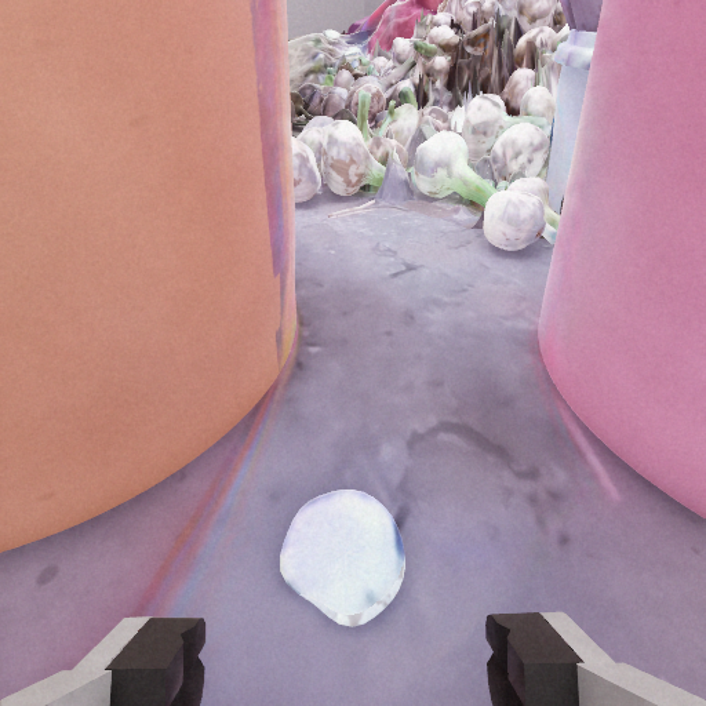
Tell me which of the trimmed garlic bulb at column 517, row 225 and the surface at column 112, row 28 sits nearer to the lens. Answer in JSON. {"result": "surface at column 112, row 28"}
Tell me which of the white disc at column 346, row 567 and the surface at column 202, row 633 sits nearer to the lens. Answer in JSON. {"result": "surface at column 202, row 633"}
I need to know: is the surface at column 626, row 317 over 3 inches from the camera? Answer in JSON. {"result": true}
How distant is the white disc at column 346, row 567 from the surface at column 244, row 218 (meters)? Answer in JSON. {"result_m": 0.120}
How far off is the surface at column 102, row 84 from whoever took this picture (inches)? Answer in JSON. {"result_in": 3.3}
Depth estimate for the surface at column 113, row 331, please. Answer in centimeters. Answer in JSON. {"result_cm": 10.9}
